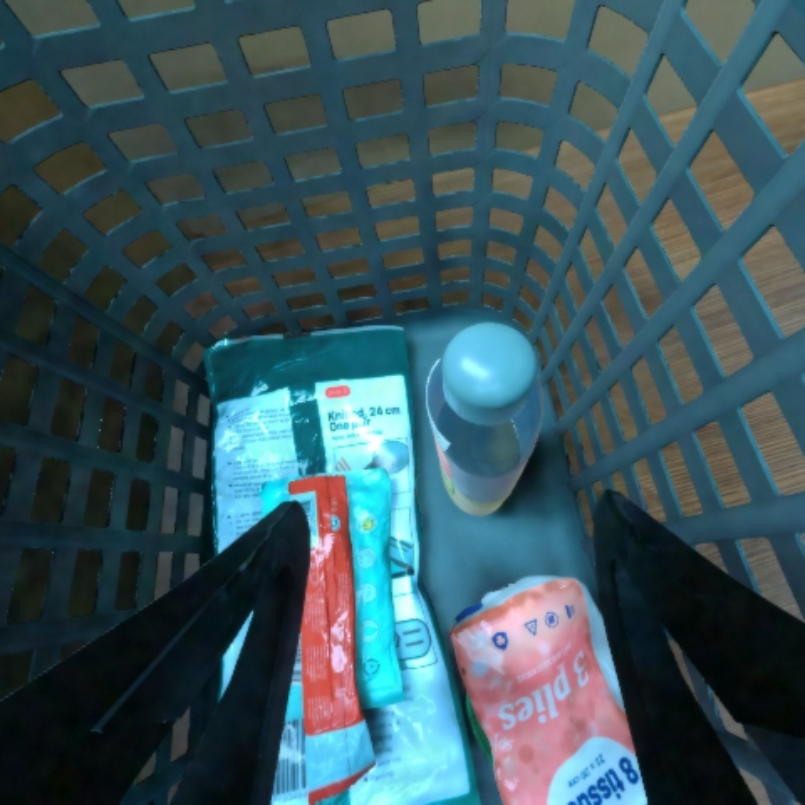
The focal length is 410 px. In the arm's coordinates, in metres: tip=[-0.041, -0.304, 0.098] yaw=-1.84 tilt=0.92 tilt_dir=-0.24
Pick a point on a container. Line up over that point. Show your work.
Container: pixel (487, 465)
Where the gripper would land: (453, 547)
Offset right in the image ≈ 0.015 m
Offset up in the image ≈ 0.023 m
Image right, in the arm's axes = (cos(yaw), sin(yaw)) = (cos(-1.84), sin(-1.84)) = (-0.266, -0.964)
Image up, in the arm's axes = (-sin(yaw), cos(yaw)) = (0.964, -0.266)
Move = offset right · image right + offset up · image up = 0.015 · (-0.266, -0.964) + 0.023 · (0.964, -0.266) = (0.018, -0.021) m
New position = tip + move = (-0.041, -0.304) + (0.018, -0.021) = (-0.023, -0.325) m
Distance to move = √(0.018² + (-0.021)²) = 0.028 m
Lined up before moving (within 0.02 m)? 0.028 ≥ 0.02, so no
